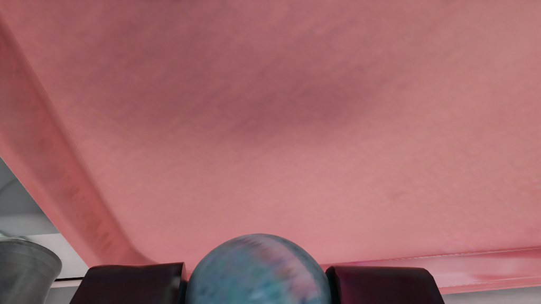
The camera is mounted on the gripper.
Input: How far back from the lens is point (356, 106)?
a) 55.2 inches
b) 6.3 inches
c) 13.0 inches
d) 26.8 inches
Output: b) 6.3 inches
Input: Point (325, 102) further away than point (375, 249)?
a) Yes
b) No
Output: b) No
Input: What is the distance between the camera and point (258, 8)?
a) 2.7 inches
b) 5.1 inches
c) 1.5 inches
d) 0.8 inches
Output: b) 5.1 inches
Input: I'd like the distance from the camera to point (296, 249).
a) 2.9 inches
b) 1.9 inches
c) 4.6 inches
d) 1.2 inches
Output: c) 4.6 inches
